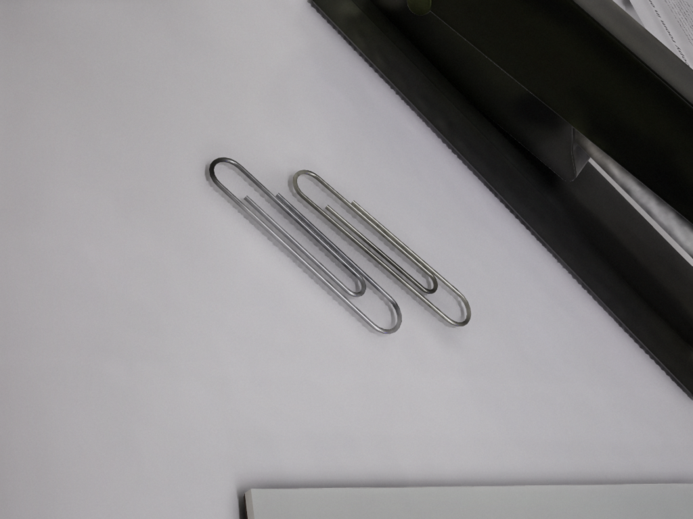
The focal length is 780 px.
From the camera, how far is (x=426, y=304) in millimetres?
169

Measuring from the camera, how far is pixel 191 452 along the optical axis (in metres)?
0.120

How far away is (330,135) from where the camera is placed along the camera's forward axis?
0.595ft

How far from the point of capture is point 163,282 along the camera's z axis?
0.133 meters

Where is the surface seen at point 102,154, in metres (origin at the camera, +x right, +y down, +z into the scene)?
(-0.044, -0.019, 0.141)

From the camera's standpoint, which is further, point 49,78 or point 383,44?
point 383,44

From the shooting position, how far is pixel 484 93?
0.667ft

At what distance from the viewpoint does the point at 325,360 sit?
0.145m

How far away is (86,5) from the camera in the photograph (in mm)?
158

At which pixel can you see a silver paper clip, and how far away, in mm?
(361, 211), 170 mm

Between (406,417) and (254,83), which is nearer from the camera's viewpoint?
(406,417)

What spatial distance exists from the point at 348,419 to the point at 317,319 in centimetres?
2.0

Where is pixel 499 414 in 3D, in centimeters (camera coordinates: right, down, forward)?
(3.2, 3.3, 16.4)

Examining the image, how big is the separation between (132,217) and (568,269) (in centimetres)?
12.2

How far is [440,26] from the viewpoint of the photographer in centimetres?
20.0

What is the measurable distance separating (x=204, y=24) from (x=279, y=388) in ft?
0.291

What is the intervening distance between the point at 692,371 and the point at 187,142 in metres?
0.143

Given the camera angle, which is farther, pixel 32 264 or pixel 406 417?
pixel 406 417
